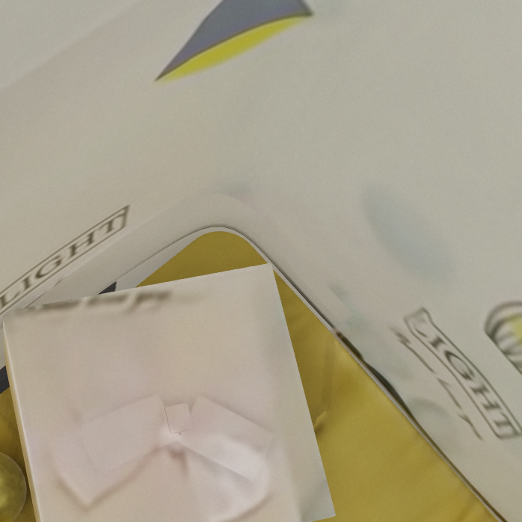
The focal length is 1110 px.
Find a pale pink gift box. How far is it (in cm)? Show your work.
Location: (220, 441)
Edges: (21, 447), (302, 384)
Size in the image = sqrt((302 - 21)**2 + (447 - 384)**2) = 288 px
True size ~ 16.6 cm
Distance = focal length * true size / size in the image = 1110 * 16.6 / 288 = 64.0 cm
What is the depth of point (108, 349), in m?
0.637
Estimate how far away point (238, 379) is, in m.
0.642
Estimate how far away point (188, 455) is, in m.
0.627
